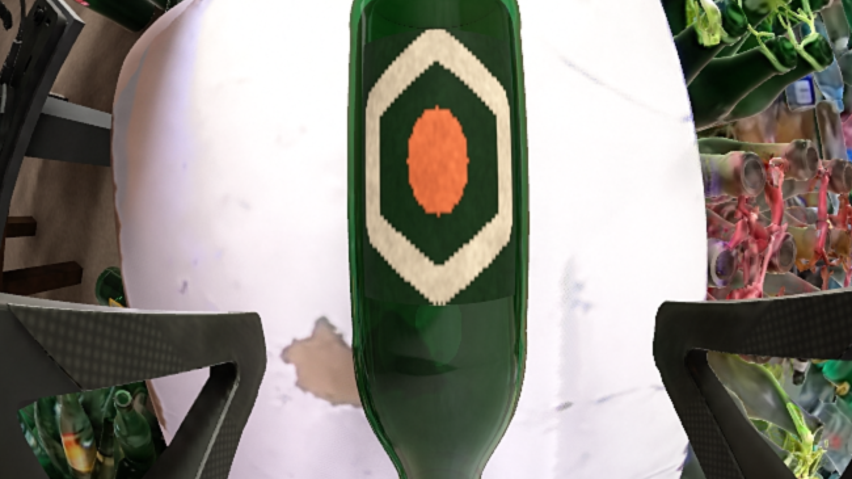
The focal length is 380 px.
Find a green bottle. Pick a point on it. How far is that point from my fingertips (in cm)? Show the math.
Where the fingertips would meet: pixel (469, 342), depth ≈ 7.8 cm
Green bottle: pixel (467, 214), depth ≈ 10.5 cm
Ahead = object depth - fingertip depth = 10.5 - 7.8 = 2.7 cm
Right of the fingertips ≈ 0.2 cm
Down from the fingertips ≈ -2.7 cm
Straight-line distance = sqrt(ahead^2 + right^2 + down^2) = sqrt(2.7^2 + 0.2^2 + (-2.7)^2) = 3.8 cm
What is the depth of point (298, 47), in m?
0.169
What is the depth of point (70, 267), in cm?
42.7
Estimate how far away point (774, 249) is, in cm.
17.0
